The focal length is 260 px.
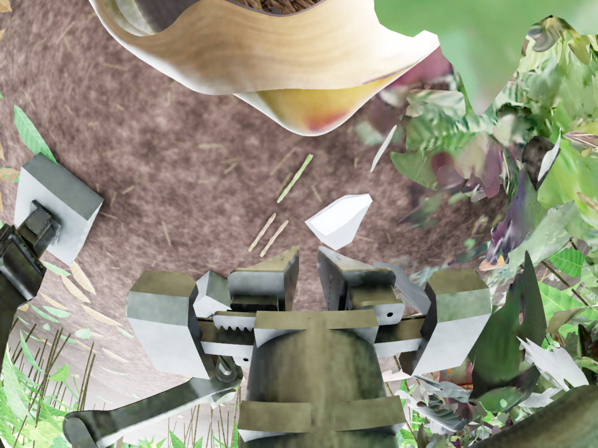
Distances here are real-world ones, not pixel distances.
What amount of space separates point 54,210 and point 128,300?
0.32m

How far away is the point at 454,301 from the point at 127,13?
25.6 cm

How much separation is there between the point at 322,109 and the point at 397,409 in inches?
9.15

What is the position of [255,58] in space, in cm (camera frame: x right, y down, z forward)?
(-2.7, -10.6, 14.3)

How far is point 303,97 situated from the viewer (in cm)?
20.8

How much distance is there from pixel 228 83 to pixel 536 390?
21.51 inches

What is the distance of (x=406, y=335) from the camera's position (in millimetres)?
115

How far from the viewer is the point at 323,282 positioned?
0.17m

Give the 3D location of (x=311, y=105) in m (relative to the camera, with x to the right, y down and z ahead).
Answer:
(0.012, -0.106, 0.219)

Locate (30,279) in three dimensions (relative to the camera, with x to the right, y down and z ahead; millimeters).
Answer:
(-325, 67, 193)

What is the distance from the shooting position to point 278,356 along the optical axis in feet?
0.28

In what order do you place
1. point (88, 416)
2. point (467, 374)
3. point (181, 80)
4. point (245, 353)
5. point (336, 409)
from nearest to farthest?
1. point (336, 409)
2. point (245, 353)
3. point (181, 80)
4. point (88, 416)
5. point (467, 374)

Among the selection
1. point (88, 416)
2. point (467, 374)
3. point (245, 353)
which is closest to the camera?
point (245, 353)

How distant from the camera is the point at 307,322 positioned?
0.316 ft

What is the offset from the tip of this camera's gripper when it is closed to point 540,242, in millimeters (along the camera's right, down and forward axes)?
(333, 6, 58)

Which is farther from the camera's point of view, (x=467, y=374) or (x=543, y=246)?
(x=467, y=374)

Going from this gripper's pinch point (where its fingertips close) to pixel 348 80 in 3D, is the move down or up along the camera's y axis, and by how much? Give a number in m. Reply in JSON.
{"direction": "up", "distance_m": 0.129}

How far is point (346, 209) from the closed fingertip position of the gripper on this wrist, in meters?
0.21

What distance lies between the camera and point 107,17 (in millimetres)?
94

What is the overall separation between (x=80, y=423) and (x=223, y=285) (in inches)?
13.55

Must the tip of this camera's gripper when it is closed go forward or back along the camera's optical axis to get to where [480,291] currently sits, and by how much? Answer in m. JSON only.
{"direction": "back", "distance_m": 0.096}

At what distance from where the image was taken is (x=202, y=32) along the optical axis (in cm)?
11.6

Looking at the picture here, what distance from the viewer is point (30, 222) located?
0.22m

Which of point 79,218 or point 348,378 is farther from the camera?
point 79,218

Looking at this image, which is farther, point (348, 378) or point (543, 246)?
point (543, 246)

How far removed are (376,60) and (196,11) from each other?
124 mm

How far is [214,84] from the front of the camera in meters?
0.16
